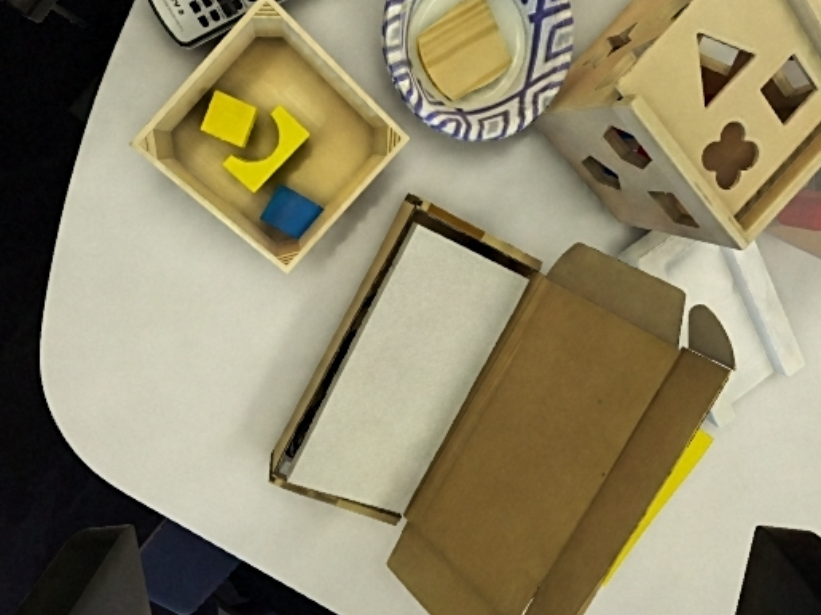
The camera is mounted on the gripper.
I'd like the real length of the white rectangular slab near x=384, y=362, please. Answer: approximately 229mm
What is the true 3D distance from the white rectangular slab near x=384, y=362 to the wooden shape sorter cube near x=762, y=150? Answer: approximately 311mm
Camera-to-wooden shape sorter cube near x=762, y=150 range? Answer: approximately 368mm
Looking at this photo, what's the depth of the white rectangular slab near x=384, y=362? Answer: approximately 422mm
